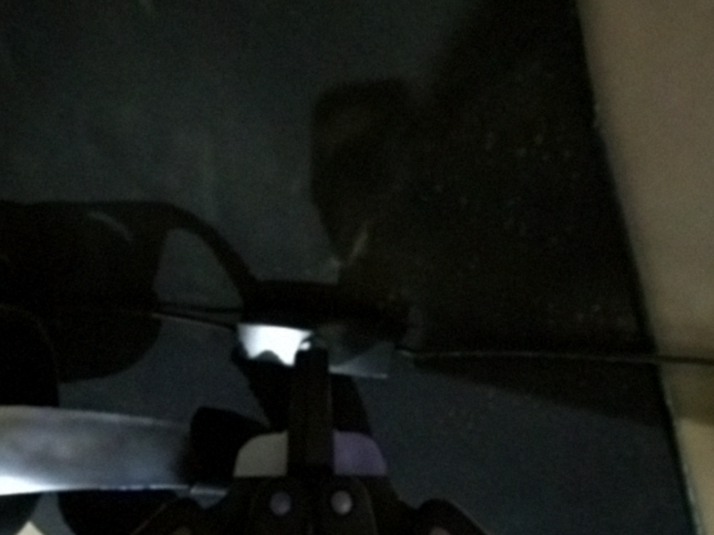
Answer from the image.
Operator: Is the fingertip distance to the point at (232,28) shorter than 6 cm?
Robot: no
